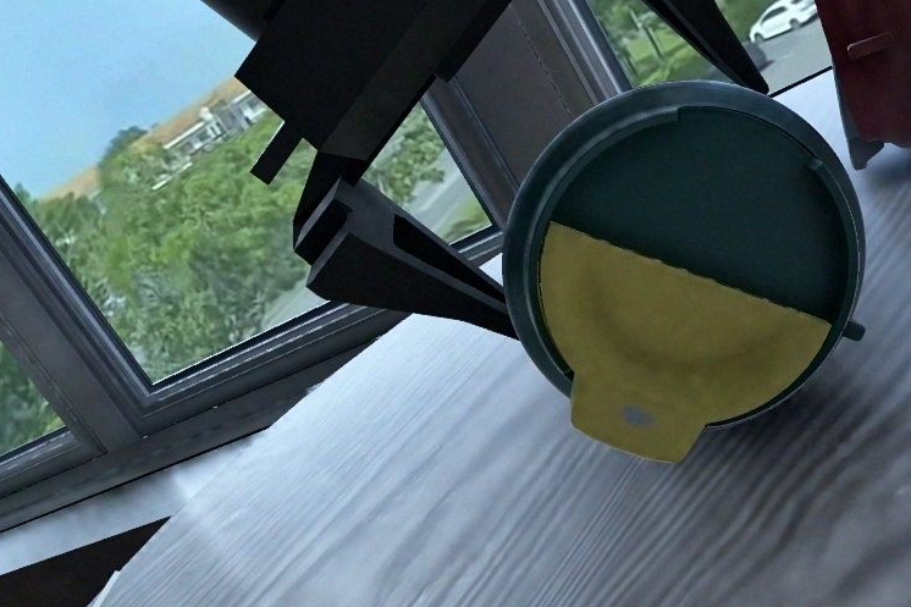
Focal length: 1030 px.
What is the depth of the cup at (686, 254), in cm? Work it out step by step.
True size: about 8.5 cm
Endpoints: (526, 351), (841, 162)
Size in the image = sqrt((841 - 526)^2 + (351 - 162)^2) = 367 px
Depth = focal length * true size / size in the image = 1030 * 8.5 / 367 = 23.9 cm
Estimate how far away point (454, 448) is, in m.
0.354
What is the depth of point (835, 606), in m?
0.191
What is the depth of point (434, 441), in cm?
37.0
